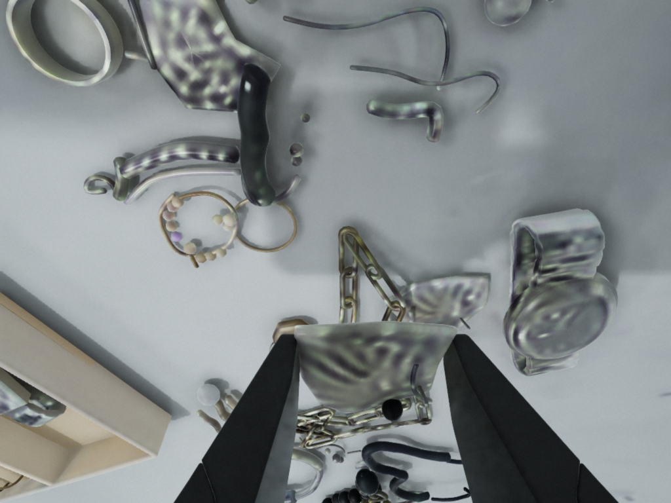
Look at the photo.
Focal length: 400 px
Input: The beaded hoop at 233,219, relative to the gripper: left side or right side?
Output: left
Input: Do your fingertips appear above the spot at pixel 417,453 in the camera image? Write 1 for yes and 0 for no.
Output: 1
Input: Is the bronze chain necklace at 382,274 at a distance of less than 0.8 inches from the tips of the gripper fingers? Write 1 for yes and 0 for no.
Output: 0
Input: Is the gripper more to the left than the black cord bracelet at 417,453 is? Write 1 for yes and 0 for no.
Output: 1
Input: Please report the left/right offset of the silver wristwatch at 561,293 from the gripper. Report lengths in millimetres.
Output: 68 millimetres to the right
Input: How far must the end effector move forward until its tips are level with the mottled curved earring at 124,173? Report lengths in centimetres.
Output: approximately 4.4 centimetres
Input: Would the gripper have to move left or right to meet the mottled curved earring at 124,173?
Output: left
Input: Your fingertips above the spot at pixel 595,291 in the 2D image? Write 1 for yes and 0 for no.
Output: 0
